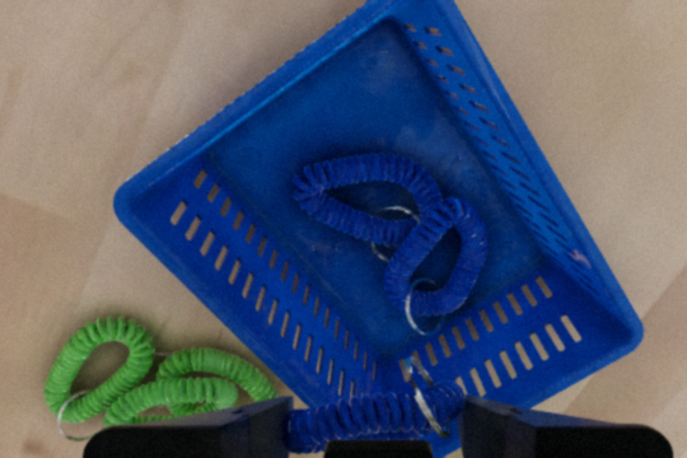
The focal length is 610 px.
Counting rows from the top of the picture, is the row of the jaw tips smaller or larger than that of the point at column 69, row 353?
larger
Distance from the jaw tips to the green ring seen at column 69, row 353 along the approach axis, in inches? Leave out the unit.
2.3
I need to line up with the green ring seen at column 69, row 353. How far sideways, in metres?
0.129 left
